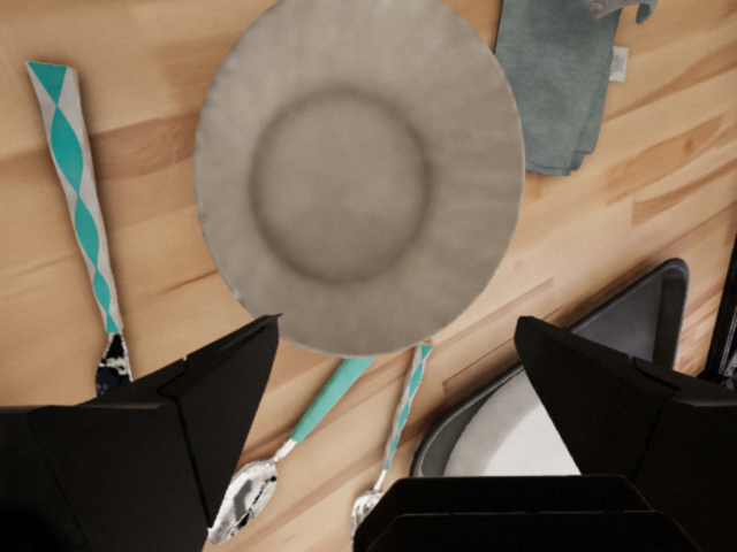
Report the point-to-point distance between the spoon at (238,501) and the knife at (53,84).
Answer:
27.0 cm
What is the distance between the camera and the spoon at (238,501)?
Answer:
23.2 cm
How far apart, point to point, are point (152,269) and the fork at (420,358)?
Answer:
20.3 cm
